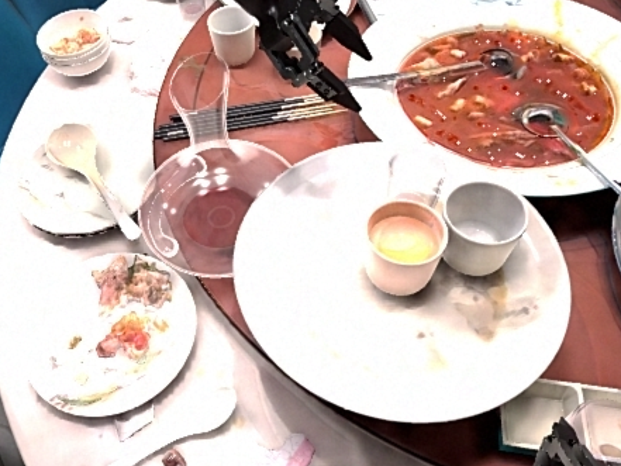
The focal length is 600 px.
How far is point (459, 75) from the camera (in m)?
0.80
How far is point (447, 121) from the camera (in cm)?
75.0
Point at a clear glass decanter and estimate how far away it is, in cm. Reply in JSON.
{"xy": [197, 185], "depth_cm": 65.6}
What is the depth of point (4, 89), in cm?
141.5
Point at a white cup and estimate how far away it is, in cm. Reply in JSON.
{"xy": [497, 224], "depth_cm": 58.4}
